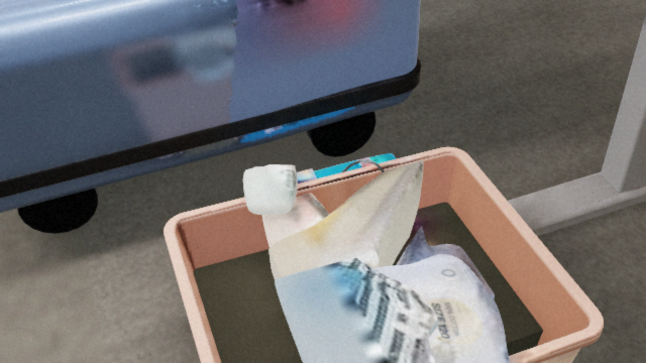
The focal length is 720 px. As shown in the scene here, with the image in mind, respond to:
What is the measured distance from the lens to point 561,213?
1.105 meters

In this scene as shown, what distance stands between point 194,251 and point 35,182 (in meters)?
0.252

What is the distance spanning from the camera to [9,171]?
977 millimetres

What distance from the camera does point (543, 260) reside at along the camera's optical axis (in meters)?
0.841

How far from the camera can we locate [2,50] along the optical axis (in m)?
0.878

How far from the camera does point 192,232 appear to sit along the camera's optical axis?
36.63 inches

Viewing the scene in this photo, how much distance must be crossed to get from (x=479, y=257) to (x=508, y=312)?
0.305 feet

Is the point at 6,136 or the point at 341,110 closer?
the point at 6,136

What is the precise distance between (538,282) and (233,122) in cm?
48.3

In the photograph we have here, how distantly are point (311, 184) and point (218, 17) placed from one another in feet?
0.821

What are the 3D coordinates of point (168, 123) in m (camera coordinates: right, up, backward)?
(-0.219, 0.082, -1.019)

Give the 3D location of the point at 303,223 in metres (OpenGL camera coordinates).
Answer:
(-0.025, -0.053, -0.905)

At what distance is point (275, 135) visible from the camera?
1.104m

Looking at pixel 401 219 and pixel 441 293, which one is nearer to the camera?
pixel 441 293

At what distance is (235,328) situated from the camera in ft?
2.914

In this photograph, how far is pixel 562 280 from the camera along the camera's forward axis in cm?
81.4

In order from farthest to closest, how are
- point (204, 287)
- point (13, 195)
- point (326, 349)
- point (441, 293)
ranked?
point (13, 195) → point (204, 287) → point (441, 293) → point (326, 349)
